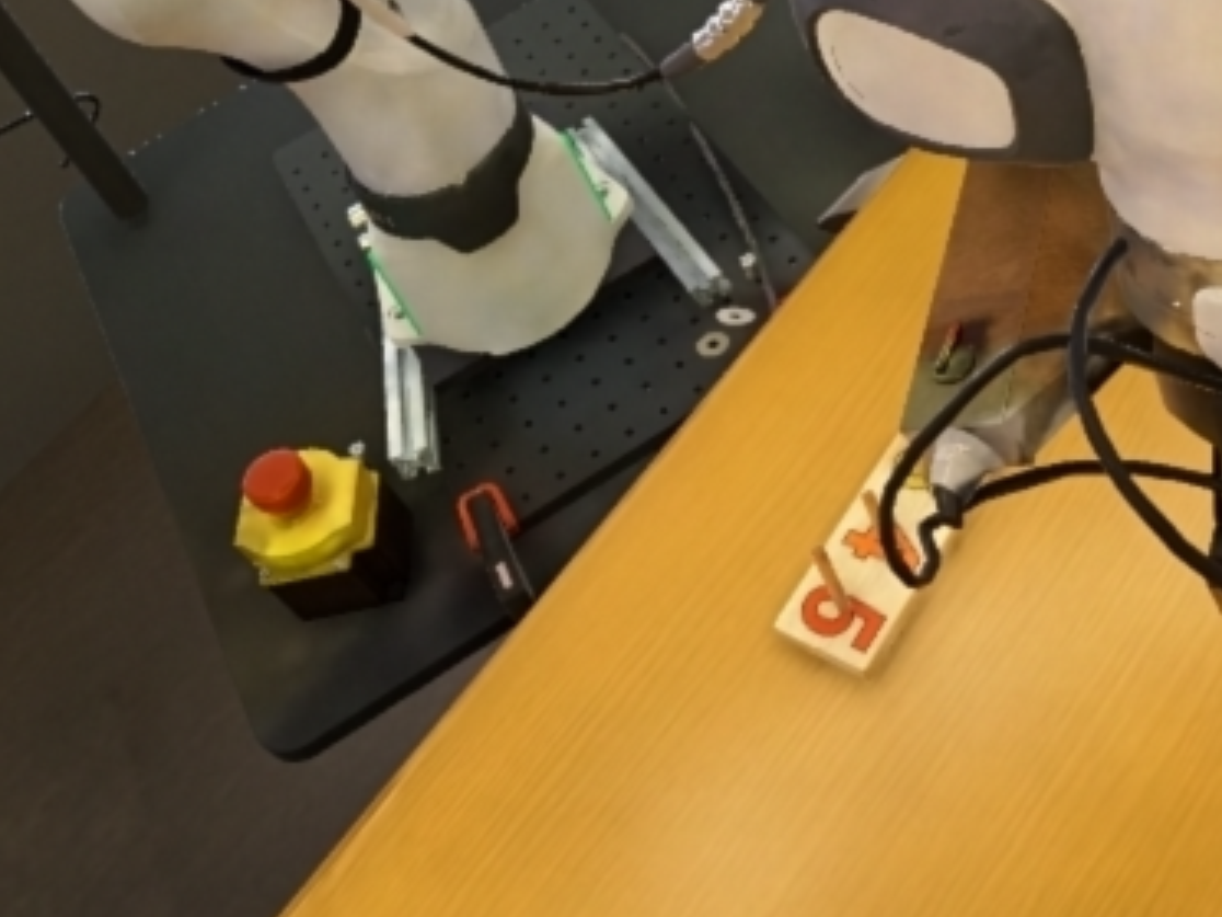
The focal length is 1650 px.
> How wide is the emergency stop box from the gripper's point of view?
0.106 m
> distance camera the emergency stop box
0.985 m
